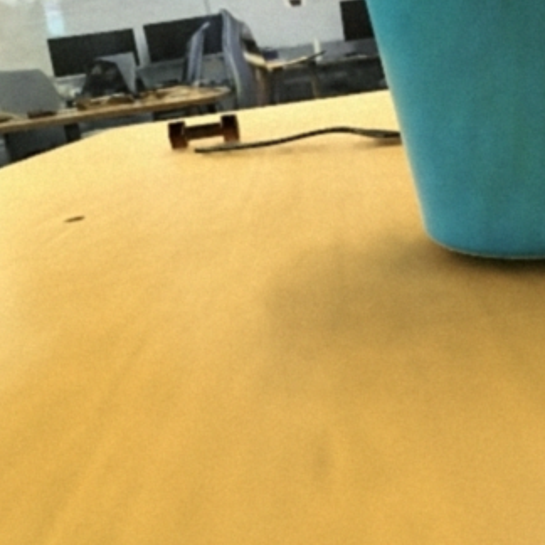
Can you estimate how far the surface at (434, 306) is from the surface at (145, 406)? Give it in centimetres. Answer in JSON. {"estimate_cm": 5.9}
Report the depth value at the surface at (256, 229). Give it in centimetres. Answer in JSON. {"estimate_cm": 21.6}
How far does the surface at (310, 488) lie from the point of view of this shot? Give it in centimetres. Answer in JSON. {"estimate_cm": 8.5}
